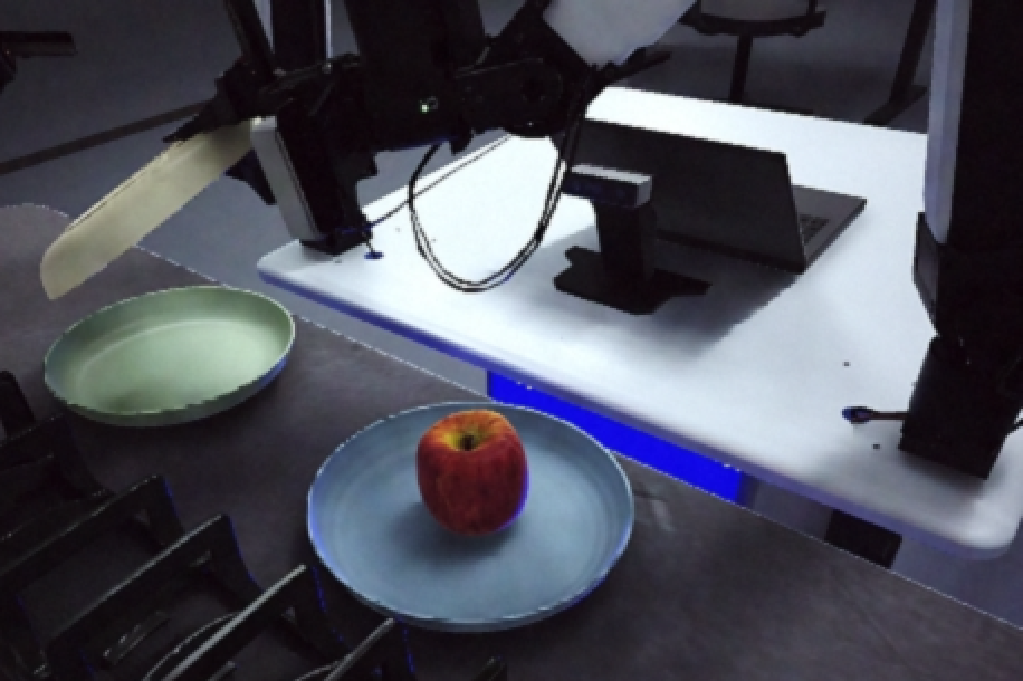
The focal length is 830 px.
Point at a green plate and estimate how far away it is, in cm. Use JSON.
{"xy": [161, 344], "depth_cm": 70.0}
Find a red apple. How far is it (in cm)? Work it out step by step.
Position in the image: (474, 501)
Opposite edges: (472, 410), (472, 535)
Apparent size = 535 - 410 = 125 px
Real size: about 7.4 cm
Distance = focal length * real size / apparent size = 830 * 7.4 / 125 = 49.1 cm
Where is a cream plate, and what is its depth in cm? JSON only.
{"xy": [159, 181], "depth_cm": 50.2}
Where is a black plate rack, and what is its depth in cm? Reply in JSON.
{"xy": [18, 577], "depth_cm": 39.6}
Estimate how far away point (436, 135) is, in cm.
48.2
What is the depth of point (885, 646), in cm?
43.3
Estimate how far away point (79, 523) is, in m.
0.416
